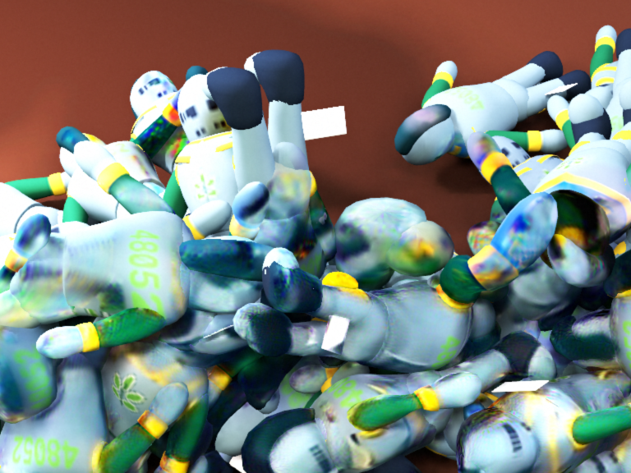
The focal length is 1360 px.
How far is pixel (220, 158) away from pixel (387, 387)?
a: 52.2cm
b: 10.8cm
c: 23.8cm
=> c
Pixel (220, 158) closer than pixel (103, 215)?
a: Yes
b: No
=> a
Compute the norm of the vector from pixel (103, 215) to pixel (230, 239).
a: 7.9cm
b: 31.0cm
c: 4.0cm
d: 15.7cm
=> b
How far does the camera sit from pixel (387, 387)?
a: 108.1cm
b: 167.6cm
c: 69.7cm
=> a
Pixel (478, 429) to pixel (226, 293), how far?
a: 43.7cm
b: 21.9cm
=> b
